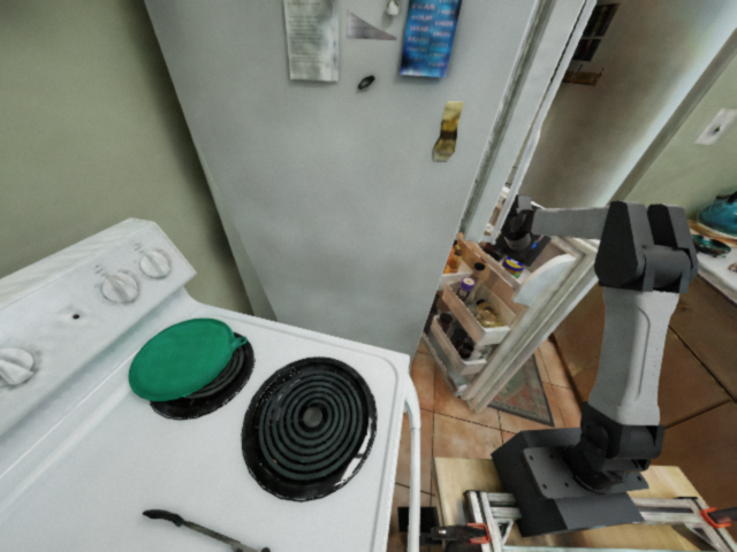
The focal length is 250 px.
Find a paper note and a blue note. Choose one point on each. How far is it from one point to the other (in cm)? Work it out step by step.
Paper note: at (321, 37), depth ≈ 43.5 cm
Blue note: at (426, 22), depth ≈ 39.6 cm
Offset in the image plane ≈ 17.2 cm
Depth offset = 43.5 − 39.6 = 3.9 cm
Total distance = √(offset in the image plane² + depth offset²) = √(17.2² + 3.9²) = 17.6 cm
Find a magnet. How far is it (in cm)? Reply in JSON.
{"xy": [439, 150], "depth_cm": 50.7}
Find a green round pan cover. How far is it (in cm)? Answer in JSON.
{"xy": [151, 370], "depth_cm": 51.5}
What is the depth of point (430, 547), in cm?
96.6
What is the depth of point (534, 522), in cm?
46.6
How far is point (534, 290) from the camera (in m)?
0.777
